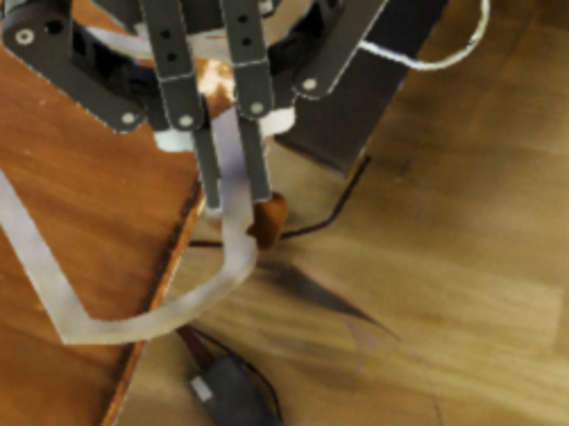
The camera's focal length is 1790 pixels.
Input: So how far away from us is the point at 225,368 in this picture in metres?
Output: 1.53
Input: So how far away from us is the adapter at pixel 221,390 in this picture in metres?
Output: 1.52
Input: So how far away from us is the curved flat bar at pixel 37,261 in this picture in metres?
Output: 0.56
Input: So how far away from us is the point at 517,69 in this picture in metres?
Output: 1.59
